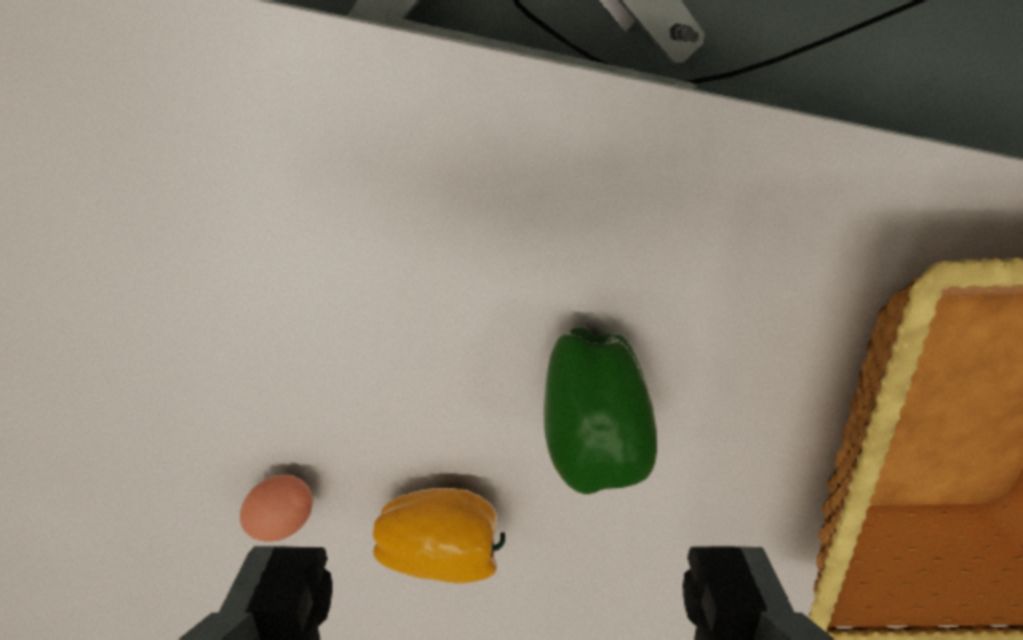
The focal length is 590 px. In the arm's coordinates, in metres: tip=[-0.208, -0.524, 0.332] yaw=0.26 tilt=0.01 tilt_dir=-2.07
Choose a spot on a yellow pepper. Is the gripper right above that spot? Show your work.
Yellow pepper: pixel (422, 535)
Going straight down, the gripper lands at: (514, 191)
Offset right in the image ≈ -0.070 m
Offset up in the image ≈ -0.254 m
Image right, in the arm's axes = (cos(yaw), sin(yaw)) = (cos(0.26), sin(0.26)) = (0.966, 0.257)
Image up, in the arm's axes = (-sin(yaw), cos(yaw)) = (-0.257, 0.966)
Move = offset right × image right + offset up × image up = -0.070 × (0.966, 0.257) + (-0.254) × (-0.257, 0.966) = (-0.002, -0.263) m
New position = tip + move = (-0.208, -0.524) + (-0.002, -0.263) = (-0.210, -0.787) m
Length of the move = √((-0.002)² + (-0.263)²) = 0.263 m
Lined up (within 0.02 m)? 0.263 ≥ 0.02, so no
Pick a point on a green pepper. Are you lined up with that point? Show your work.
Green pepper: pixel (589, 432)
Going straight down, the gripper lands at: (514, 191)
Offset right in the image ≈ 0.050 m
Offset up in the image ≈ -0.135 m
Image right, in the arm's axes = (cos(yaw), sin(yaw)) = (cos(0.26), sin(0.26)) = (0.966, 0.257)
Image up, in the arm's axes = (-sin(yaw), cos(yaw)) = (-0.257, 0.966)
Move = offset right × image right + offset up × image up = 0.050 × (0.966, 0.257) + (-0.135) × (-0.257, 0.966) = (0.083, -0.118) m
New position = tip + move = (-0.208, -0.524) + (0.083, -0.118) = (-0.125, -0.642) m
Length of the move = √(0.083² + (-0.118)²) = 0.144 m
Lined up (within 0.02 m)? 0.144 ≥ 0.02, so no
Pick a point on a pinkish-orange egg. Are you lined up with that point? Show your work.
Pinkish-orange egg: pixel (270, 506)
Going straight down, the gripper lands at: (514, 191)
Offset right in the image ≈ -0.193 m
Offset up in the image ≈ -0.243 m
Image right, in the arm's axes = (cos(yaw), sin(yaw)) = (cos(0.26), sin(0.26)) = (0.966, 0.257)
Image up, in the arm's axes = (-sin(yaw), cos(yaw)) = (-0.257, 0.966)
Move = offset right × image right + offset up × image up = -0.193 × (0.966, 0.257) + (-0.243) × (-0.257, 0.966) = (-0.124, -0.284) m
New position = tip + move = (-0.208, -0.524) + (-0.124, -0.284) = (-0.332, -0.808) m
Length of the move = √((-0.124)² + (-0.284)²) = 0.310 m
Lined up (within 0.02 m)? 0.310 ≥ 0.02, so no
